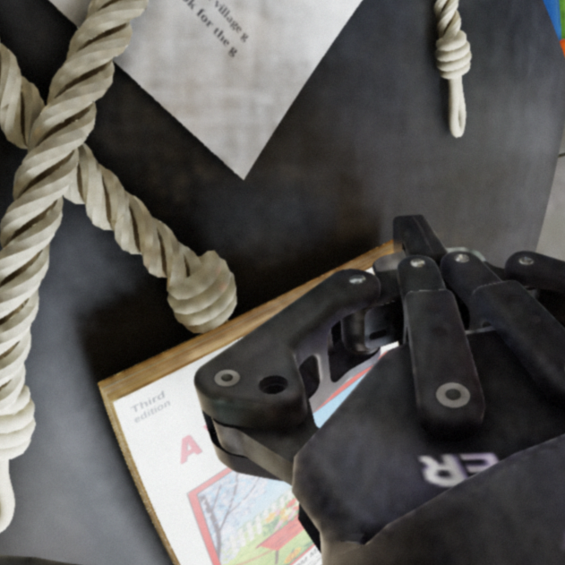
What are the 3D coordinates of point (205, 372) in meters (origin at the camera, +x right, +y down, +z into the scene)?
(-0.016, 0.019, 0.094)

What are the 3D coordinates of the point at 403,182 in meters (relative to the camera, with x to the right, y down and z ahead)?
(0.054, -0.045, 0.193)

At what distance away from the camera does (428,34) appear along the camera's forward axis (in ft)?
0.573

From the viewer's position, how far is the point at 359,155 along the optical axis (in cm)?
16.7

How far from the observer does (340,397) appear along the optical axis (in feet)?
0.590

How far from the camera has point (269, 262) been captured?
0.152 m

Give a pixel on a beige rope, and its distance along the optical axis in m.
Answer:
(55, 134), 0.076 m

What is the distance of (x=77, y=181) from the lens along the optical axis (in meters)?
0.092

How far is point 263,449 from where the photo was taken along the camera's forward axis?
0.282 ft

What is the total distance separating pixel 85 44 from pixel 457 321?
96 millimetres

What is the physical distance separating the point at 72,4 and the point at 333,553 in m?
0.116

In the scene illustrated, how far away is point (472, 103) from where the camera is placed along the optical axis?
22.0 centimetres

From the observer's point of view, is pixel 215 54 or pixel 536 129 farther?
pixel 536 129

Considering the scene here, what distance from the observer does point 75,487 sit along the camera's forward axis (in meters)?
0.123

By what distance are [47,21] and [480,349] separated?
12.1cm

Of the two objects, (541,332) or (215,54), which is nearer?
(541,332)

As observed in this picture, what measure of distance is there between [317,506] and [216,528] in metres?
0.103

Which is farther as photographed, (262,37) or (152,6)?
(262,37)
